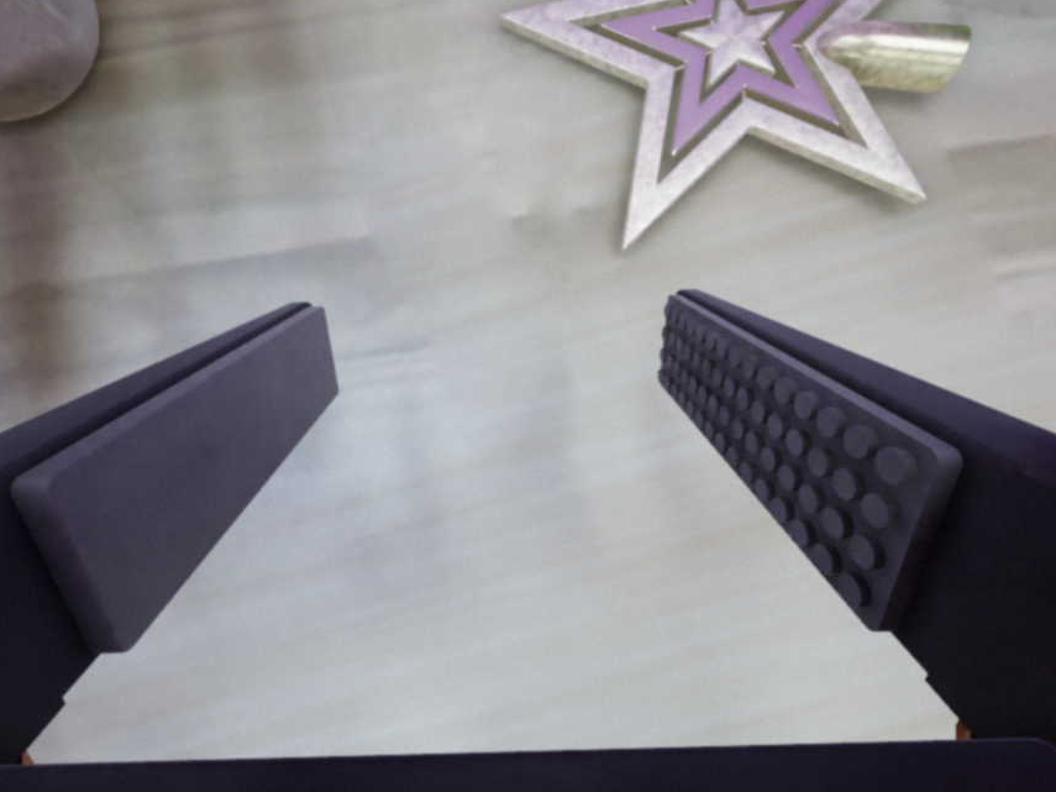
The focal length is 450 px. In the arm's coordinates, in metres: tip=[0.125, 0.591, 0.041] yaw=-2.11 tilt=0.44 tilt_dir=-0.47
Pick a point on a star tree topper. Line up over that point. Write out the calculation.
Star tree topper: at (825, 72)
Where the gripper would land: (502, 351)
Gap right in the image ~ 0.108 m
Gap up in the image ~ 0.087 m
Image right, in the arm's axes = (cos(yaw), sin(yaw)) = (cos(-2.11), sin(-2.11)) = (-0.513, -0.858)
Image up, in the arm's axes = (-sin(yaw), cos(yaw)) = (0.858, -0.513)
Move = gap right * image right + gap up * image up = 0.108 * (-0.513, -0.858) + 0.087 * (0.858, -0.513) = (0.019, -0.137) m
Target = tip + move = (0.125, 0.591) + (0.019, -0.137) = (0.144, 0.454) m
Length of the move = sqrt(0.019**2 + (-0.137)**2) = 0.138 m
Already lined up (within 0.02 m)? 0.138 >= 0.02, so no
